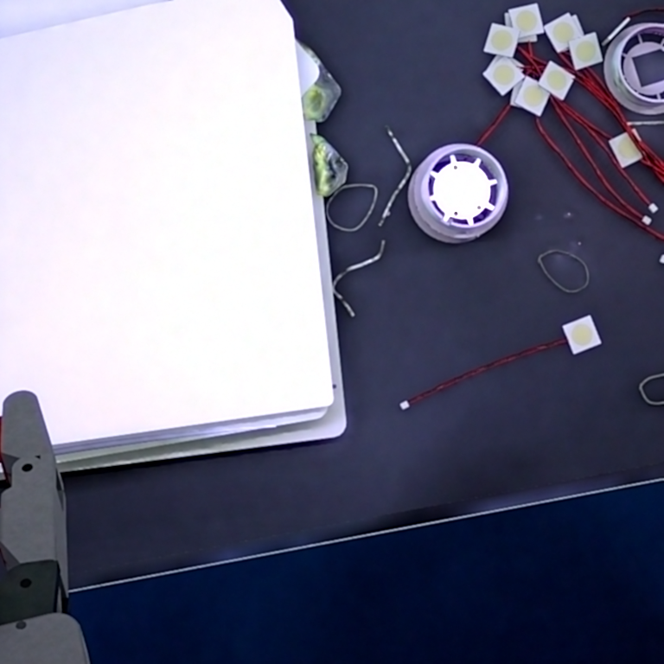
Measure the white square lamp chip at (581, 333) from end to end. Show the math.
Actual size ≈ 1.8 cm
Edges: (576, 320), (587, 348)
Apparent size = √((587 − 576)² + (348 − 320)²) = 30 px
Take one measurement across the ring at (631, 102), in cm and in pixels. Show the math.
Actual size ≈ 5.4 cm
Edges: (633, 25), (633, 111)
Apparent size = 111 − 25 = 86 px
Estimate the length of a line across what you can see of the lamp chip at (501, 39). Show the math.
Actual size ≈ 1.9 cm
Edges: (498, 55), (505, 25)
Apparent size = √((505 − 498)² + (55 − 25)²) = 31 px
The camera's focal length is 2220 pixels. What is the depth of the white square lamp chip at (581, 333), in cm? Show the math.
Distance from the camera = focal length × actual size / apparent size = 2220 × 1.8 / 30 = 133.2 cm
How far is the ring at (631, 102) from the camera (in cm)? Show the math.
Distance from the camera = focal length × actual size / apparent size = 2220 × 5.4 / 86 = 139.4 cm
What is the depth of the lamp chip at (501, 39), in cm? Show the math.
Distance from the camera = focal length × actual size / apparent size = 2220 × 1.9 / 31 = 136.1 cm
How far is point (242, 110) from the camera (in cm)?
132.2
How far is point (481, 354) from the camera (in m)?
1.374
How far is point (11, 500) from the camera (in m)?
1.124
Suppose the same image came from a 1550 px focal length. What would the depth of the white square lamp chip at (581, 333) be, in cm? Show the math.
Distance from the camera = focal length × actual size / apparent size = 1550 × 1.8 / 30 = 93.0 cm
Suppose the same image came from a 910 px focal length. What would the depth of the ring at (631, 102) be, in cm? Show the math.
Distance from the camera = focal length × actual size / apparent size = 910 × 5.4 / 86 = 57.1 cm
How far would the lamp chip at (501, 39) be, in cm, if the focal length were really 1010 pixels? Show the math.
Distance from the camera = focal length × actual size / apparent size = 1010 × 1.9 / 31 = 61.9 cm
